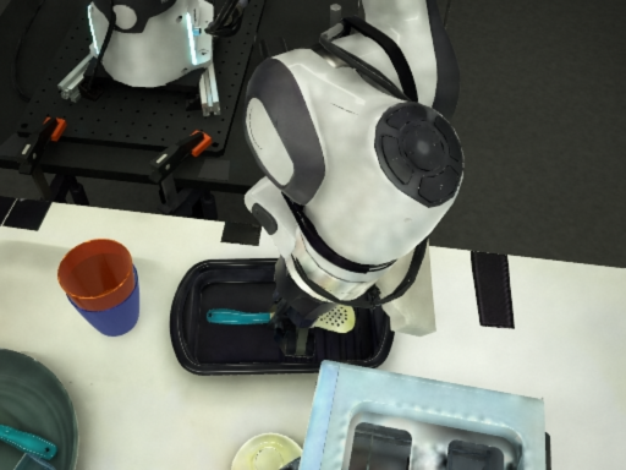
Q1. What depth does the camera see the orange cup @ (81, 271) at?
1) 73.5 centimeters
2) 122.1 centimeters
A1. 1

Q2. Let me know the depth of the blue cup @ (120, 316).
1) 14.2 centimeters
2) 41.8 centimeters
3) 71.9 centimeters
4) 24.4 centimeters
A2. 3

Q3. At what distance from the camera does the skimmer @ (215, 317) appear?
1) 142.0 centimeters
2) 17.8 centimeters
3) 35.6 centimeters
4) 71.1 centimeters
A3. 4

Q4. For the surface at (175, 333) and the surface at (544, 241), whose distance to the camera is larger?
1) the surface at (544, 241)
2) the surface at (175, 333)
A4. 1

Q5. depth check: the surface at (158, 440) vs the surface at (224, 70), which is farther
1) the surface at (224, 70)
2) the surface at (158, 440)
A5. 1

